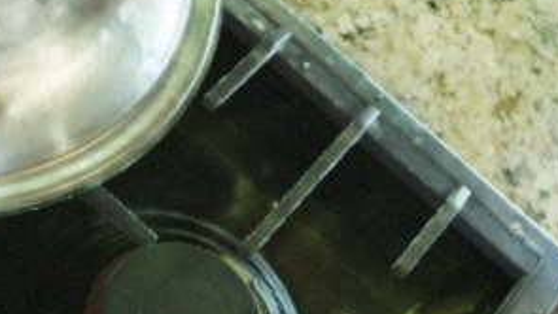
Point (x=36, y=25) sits 62.1 centimeters from the camera.
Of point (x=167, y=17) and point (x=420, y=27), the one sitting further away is point (x=420, y=27).
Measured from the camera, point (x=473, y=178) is 80.0 centimeters away.
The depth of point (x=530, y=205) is 83.6 centimeters.
